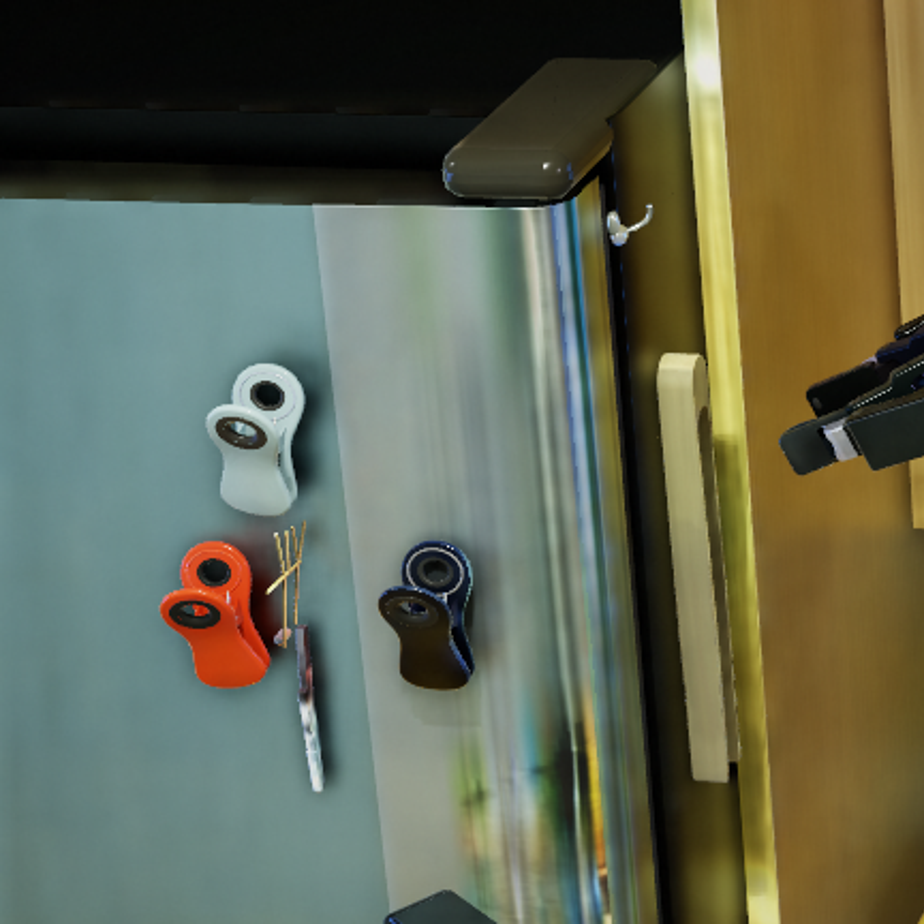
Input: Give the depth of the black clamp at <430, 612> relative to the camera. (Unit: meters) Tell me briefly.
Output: I'd say 1.75 m.
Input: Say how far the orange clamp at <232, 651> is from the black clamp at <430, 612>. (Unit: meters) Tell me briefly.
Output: My estimate is 0.11 m.
